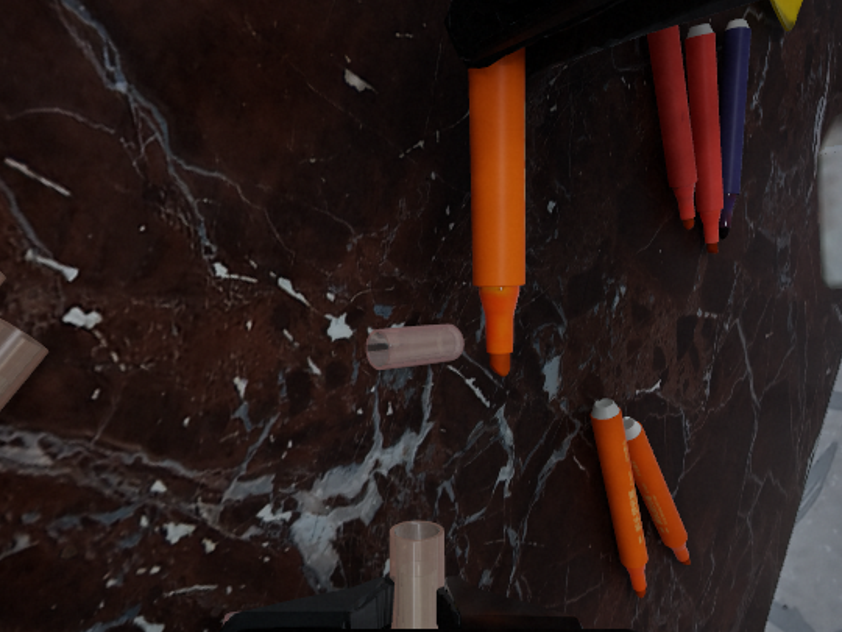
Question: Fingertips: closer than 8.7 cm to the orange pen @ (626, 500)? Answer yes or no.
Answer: No

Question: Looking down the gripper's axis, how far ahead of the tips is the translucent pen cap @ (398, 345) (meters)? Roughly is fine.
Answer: The forward offset of the translucent pen cap @ (398, 345) from the gripper's fingertips along the tool axis is 0.06 m.

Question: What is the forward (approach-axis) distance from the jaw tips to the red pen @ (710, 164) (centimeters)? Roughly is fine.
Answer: Along the gripper's pointing direction, the red pen @ (710, 164) lies ahead of the fingertips by 22 cm.

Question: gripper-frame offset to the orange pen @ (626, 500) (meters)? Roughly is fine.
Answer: The hand-frame displacement from the fingertips to the orange pen @ (626, 500) is 0.10 m right, 0.03 m down and 0.16 m forward.

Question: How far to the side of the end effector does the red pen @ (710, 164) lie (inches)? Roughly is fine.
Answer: For the fingers to line up with the red pen @ (710, 164), the hand should shift 6 in right.

